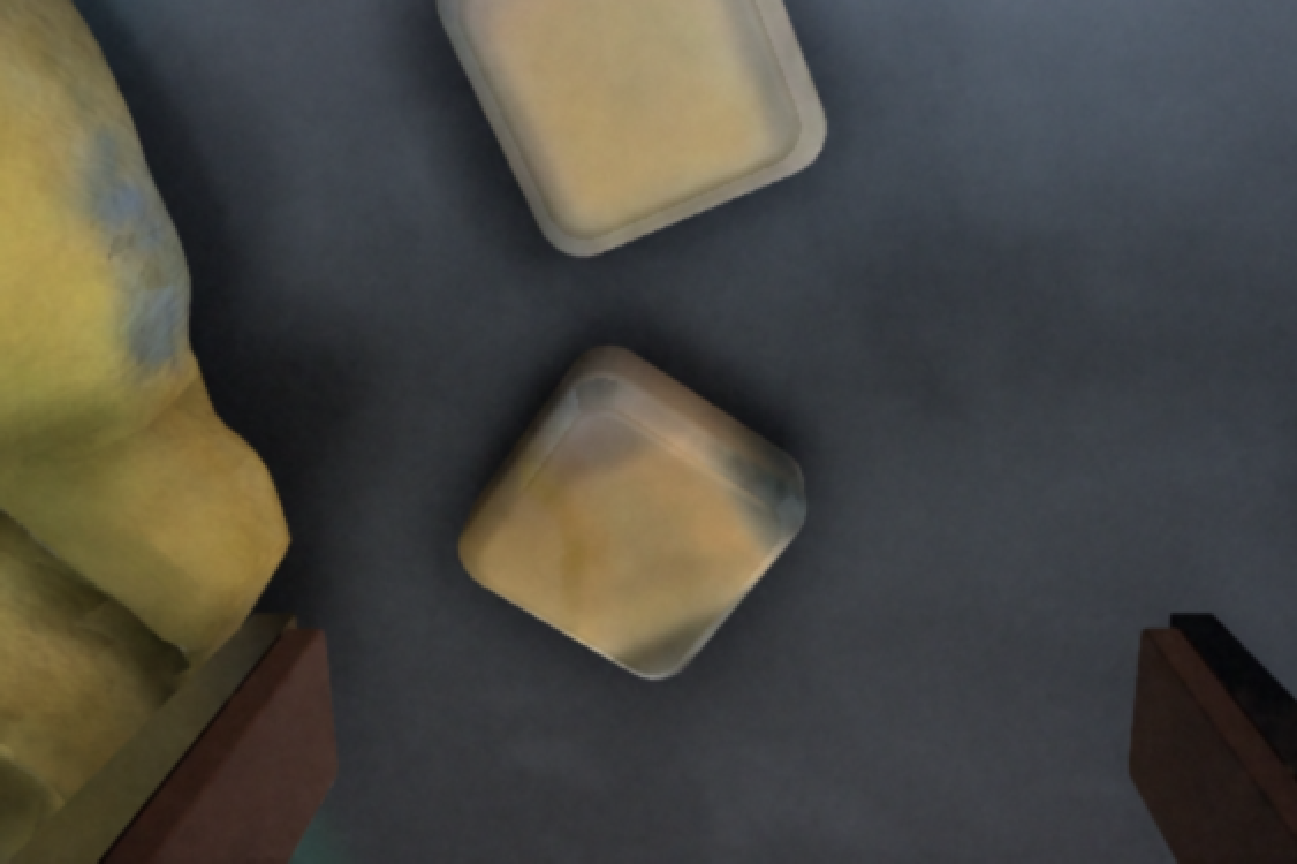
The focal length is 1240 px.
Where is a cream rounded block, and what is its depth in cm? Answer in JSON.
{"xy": [689, 79], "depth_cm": 12.7}
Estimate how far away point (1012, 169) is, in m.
0.145
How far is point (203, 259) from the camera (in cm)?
14.9
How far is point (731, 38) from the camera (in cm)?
12.6
